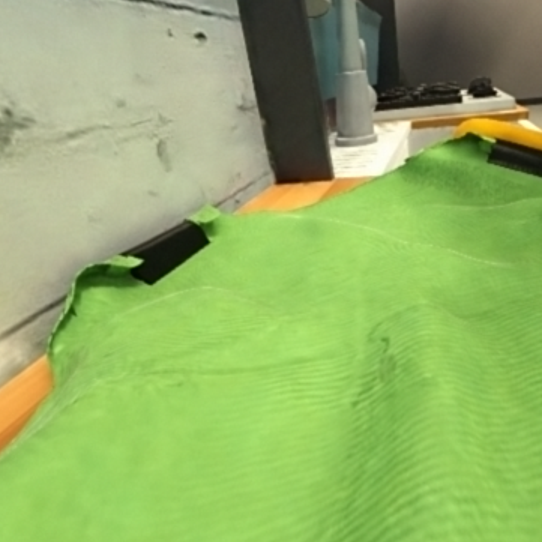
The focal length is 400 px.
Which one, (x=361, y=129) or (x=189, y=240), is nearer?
(x=189, y=240)

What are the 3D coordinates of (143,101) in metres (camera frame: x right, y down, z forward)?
(-0.055, -0.080, 0.197)

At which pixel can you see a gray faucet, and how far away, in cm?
[347,35], 39.4 cm

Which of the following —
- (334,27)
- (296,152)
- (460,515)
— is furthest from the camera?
(334,27)

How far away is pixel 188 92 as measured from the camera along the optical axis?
22.7 cm

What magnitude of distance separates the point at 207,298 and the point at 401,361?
0.238ft

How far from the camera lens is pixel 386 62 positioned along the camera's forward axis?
2.719ft

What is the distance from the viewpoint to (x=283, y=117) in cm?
29.7

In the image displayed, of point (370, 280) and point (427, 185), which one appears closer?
point (370, 280)

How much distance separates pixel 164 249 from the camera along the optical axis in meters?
0.19

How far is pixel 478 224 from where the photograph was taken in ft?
0.55

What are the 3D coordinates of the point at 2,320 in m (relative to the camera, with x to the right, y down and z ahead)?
(-0.079, 0.015, 0.140)

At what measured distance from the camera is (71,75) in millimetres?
164

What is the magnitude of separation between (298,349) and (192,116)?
0.17 metres

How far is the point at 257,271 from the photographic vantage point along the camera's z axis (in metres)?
0.17

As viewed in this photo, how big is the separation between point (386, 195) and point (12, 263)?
0.593 feet

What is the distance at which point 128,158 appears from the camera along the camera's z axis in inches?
7.42

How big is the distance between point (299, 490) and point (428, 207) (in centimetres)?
17.1
